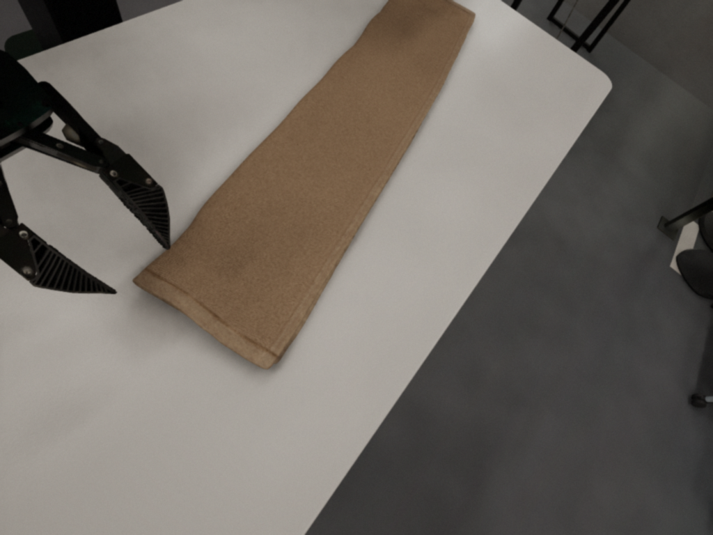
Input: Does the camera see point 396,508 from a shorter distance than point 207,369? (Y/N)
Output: N
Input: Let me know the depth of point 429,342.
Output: 43.2 cm
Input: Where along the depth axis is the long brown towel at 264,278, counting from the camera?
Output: 40.9 cm
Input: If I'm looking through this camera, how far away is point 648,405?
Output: 142.4 cm
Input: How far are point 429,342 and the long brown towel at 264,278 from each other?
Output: 19.7 cm
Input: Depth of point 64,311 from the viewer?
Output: 35.7 cm
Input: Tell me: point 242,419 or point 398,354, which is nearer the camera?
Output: point 242,419
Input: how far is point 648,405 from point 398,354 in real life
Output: 151.2 cm
